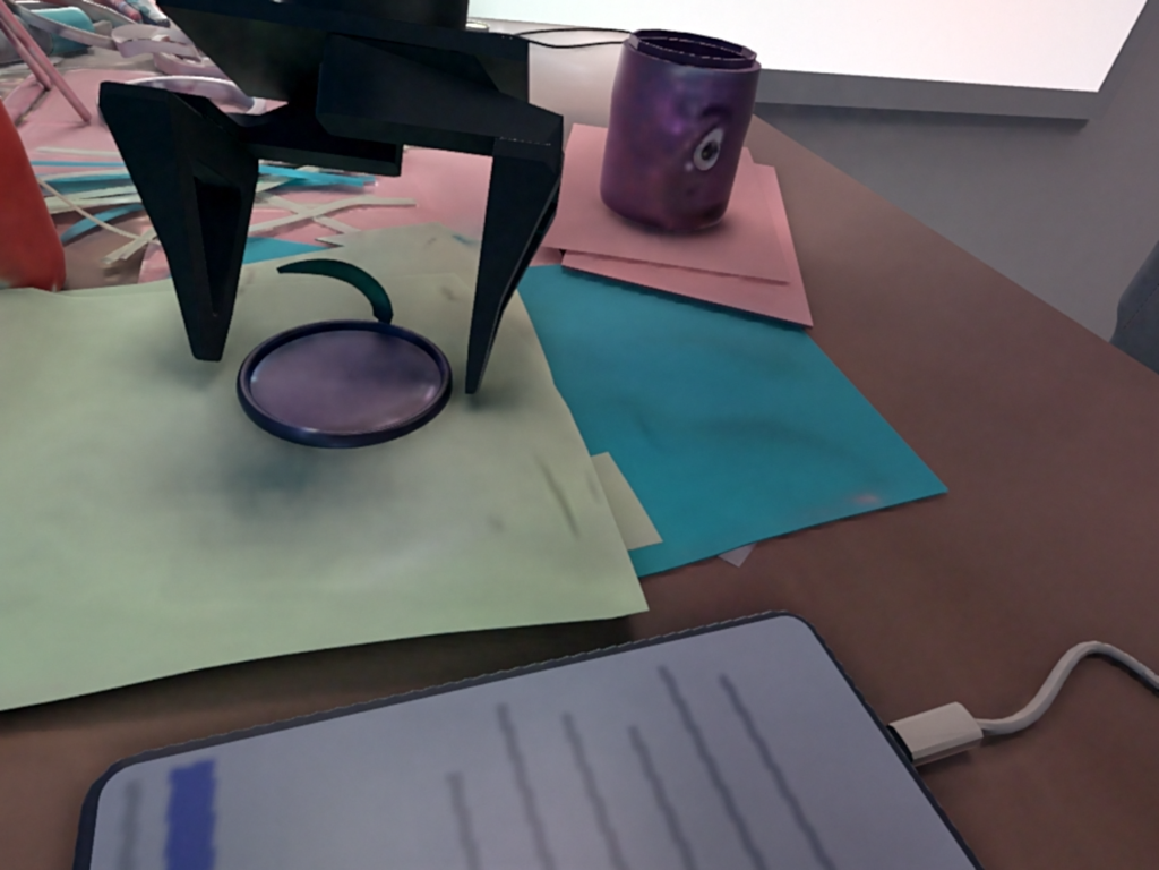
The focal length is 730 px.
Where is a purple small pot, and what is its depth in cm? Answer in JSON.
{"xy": [686, 77], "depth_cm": 33.4}
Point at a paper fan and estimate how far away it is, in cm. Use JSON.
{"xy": [18, 37], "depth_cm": 36.6}
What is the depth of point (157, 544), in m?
0.18
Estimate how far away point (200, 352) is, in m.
0.23
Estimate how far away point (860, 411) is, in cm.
28.2
